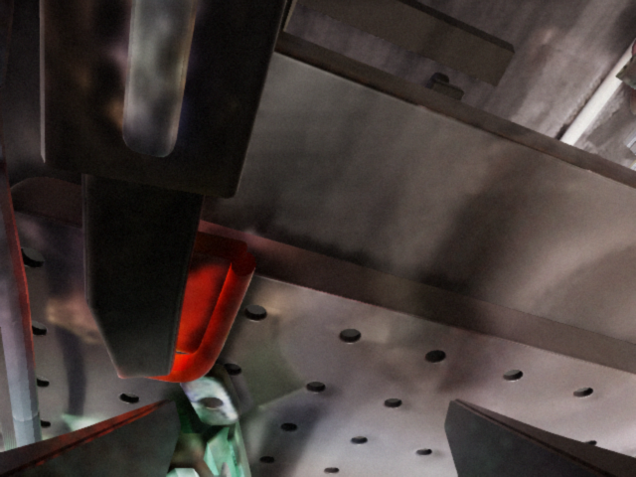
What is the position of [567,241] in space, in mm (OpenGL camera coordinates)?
(63, -1, -107)

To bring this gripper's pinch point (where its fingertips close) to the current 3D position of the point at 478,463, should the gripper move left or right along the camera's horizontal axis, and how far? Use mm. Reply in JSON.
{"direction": "right", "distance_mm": 37}

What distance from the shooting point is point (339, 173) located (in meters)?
0.094

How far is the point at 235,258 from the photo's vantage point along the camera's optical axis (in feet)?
0.279

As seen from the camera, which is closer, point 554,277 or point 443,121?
point 443,121

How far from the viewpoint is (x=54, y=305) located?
0.334 ft

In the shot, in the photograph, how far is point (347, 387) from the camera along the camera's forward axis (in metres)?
0.124

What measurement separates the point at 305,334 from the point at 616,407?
104mm

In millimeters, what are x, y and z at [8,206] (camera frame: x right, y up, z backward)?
(-50, 5, -68)

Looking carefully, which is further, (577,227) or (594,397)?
(594,397)

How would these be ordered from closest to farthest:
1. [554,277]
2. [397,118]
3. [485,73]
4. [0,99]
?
1. [0,99]
2. [397,118]
3. [554,277]
4. [485,73]

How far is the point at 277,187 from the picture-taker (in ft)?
0.316

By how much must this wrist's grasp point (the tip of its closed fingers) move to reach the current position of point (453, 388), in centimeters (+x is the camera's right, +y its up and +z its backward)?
(4.2, 0.3, -1.1)

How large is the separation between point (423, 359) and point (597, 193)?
0.059m

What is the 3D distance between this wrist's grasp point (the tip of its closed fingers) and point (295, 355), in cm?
1.6

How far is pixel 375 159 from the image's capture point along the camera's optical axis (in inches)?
3.62

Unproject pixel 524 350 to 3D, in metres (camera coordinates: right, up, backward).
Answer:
(0.056, -0.030, -0.113)

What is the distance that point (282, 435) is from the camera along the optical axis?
0.143 metres

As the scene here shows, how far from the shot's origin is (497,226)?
0.339 ft

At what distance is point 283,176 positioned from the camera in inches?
3.72

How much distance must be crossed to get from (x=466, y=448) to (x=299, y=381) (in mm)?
47

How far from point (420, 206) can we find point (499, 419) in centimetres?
4.8

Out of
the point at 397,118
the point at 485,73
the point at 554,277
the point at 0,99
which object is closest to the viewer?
the point at 0,99

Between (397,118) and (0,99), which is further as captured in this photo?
(397,118)

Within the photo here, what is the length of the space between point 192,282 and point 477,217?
0.068 meters

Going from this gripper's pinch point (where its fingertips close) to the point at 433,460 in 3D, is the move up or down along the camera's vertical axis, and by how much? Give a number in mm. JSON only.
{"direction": "down", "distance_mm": 35}

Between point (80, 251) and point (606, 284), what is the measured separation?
0.134 meters
